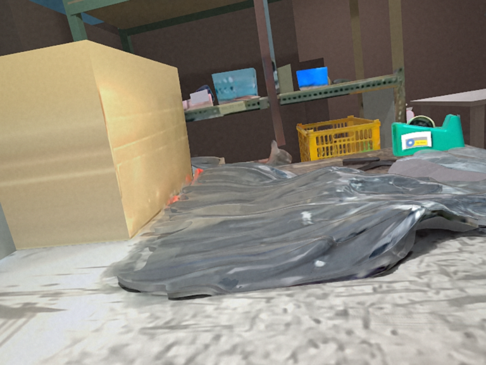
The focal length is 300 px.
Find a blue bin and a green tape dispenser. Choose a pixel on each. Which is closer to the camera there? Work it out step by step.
Blue bin: pixel (317, 77), depth ≈ 111.8 cm
Green tape dispenser: pixel (444, 137), depth ≈ 95.3 cm
Compare the depths: 95.3 < 111.8
Answer: green tape dispenser
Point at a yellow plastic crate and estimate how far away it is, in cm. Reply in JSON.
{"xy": [305, 144], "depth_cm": 134.5}
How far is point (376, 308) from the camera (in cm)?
36.2
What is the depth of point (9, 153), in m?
0.663
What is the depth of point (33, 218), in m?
0.704
